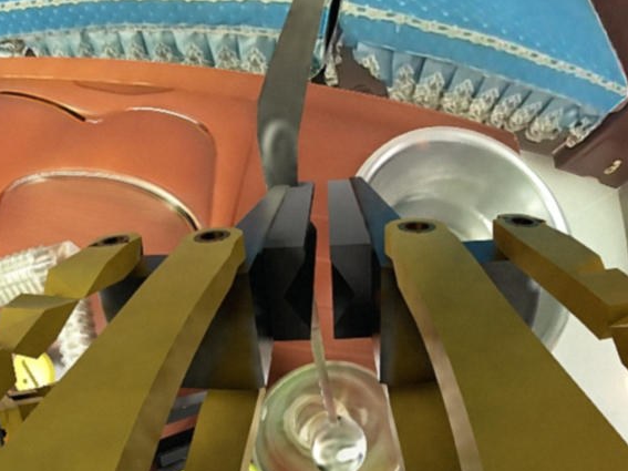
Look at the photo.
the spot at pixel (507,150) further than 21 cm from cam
Yes.

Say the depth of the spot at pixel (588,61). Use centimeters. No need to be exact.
72

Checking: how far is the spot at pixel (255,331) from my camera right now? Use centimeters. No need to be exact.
6

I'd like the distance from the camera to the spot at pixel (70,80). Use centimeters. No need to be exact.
38

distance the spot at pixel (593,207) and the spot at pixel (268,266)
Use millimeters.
1365

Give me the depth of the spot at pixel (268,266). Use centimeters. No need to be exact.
7

